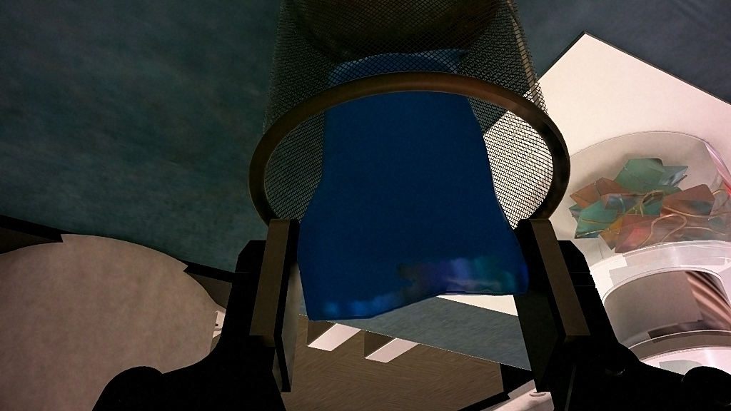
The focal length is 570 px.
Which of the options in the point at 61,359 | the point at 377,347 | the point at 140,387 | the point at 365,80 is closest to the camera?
the point at 140,387

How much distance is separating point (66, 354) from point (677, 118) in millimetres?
347

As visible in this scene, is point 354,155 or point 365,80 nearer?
point 365,80

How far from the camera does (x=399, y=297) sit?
0.427 feet

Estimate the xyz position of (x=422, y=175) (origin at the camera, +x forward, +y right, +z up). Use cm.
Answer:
(15.6, 1.6, 0.8)

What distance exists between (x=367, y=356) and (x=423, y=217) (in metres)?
0.510

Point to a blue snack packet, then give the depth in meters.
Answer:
(361,244), 0.137 meters

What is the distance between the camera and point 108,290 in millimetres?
348

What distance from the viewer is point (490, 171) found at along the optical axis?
158 millimetres

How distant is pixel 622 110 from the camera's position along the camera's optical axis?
27.0 cm

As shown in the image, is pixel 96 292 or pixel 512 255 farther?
pixel 96 292

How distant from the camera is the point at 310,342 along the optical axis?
59.7 centimetres

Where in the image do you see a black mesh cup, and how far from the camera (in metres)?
(403, 18), 0.227 metres

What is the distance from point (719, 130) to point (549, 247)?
0.659 feet

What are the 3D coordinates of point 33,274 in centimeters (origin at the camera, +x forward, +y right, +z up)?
(34.7, -20.1, -4.2)

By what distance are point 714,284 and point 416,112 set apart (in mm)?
174

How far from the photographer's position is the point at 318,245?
13.9 centimetres

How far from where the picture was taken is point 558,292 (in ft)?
0.410

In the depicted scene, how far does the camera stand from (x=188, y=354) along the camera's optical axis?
0.384 meters
